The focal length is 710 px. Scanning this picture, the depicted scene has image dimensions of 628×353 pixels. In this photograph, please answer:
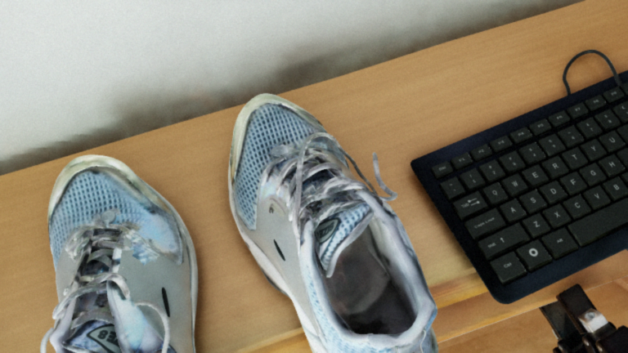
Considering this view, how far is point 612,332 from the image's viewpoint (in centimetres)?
56.0

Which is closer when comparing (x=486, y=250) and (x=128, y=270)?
(x=128, y=270)

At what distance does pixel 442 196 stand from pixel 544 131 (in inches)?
4.26

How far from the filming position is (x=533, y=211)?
22.52 inches

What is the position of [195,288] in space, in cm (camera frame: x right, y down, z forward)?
(-9.2, 8.6, 54.8)

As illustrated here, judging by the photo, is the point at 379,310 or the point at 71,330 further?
the point at 379,310

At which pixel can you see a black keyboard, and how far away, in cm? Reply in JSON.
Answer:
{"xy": [536, 204], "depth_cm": 57.3}

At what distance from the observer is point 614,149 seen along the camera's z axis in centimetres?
59.6

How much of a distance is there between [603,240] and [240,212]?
0.948 ft

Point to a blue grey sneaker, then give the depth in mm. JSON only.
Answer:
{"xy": [284, 207], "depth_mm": 512}

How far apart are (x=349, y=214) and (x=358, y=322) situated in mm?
99

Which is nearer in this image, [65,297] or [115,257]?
[65,297]

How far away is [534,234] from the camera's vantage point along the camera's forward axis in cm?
56.2

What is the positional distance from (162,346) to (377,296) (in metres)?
0.17

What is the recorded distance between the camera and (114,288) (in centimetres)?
46.4

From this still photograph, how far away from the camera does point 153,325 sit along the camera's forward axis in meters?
0.46

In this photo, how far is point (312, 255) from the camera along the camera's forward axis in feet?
1.50

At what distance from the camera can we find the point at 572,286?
590 mm

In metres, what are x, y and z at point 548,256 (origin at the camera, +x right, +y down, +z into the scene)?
(0.183, 0.062, 0.554)
